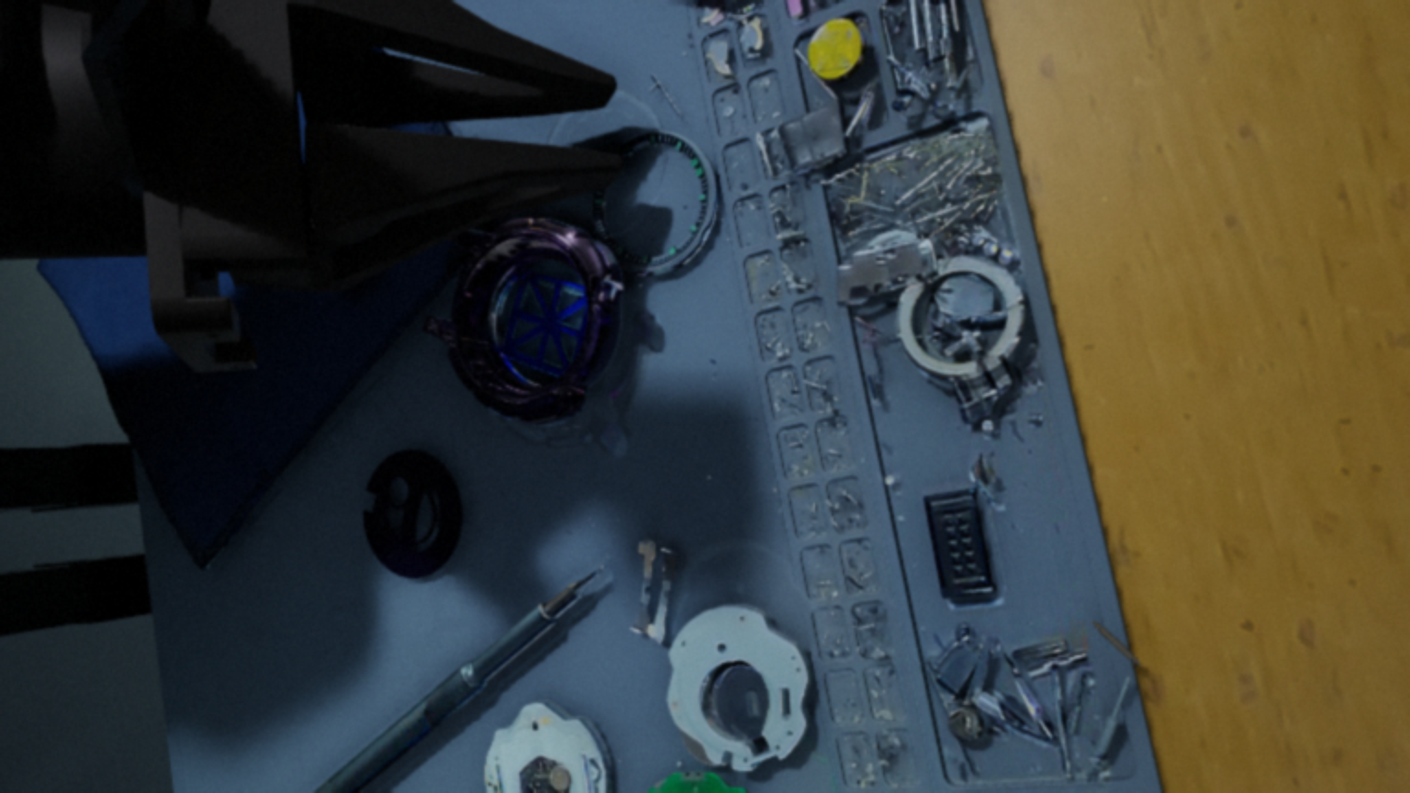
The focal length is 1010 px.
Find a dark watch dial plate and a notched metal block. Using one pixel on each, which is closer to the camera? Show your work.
Dark watch dial plate: pixel (423, 474), depth ≈ 29.9 cm
Notched metal block: pixel (856, 272), depth ≈ 23.6 cm
Comparison: 23.6 < 29.9
Closer to the camera: notched metal block
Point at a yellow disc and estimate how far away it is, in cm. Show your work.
Location: (843, 41)
Opposite edges: (813, 74), (859, 27)
Apparent span = √((859 − 813)² + (74 − 27)²) = 66 px
Real span ≈ 1.5 cm
Depth = focal length × real span / apparent span = 1010 × 1.5 / 66 = 23.0 cm
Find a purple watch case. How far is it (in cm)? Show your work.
Location: (511, 342)
Opposite edges: (496, 412), (556, 220)
Apparent span = √((556 − 496)² + (412 − 220)²) = 201 px
Real span ≈ 5.4 cm
Depth = focal length × real span / apparent span = 1010 × 5.4 / 201 = 27.1 cm
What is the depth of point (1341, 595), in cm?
19.8
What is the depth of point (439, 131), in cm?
29.5
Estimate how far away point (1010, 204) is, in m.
0.224
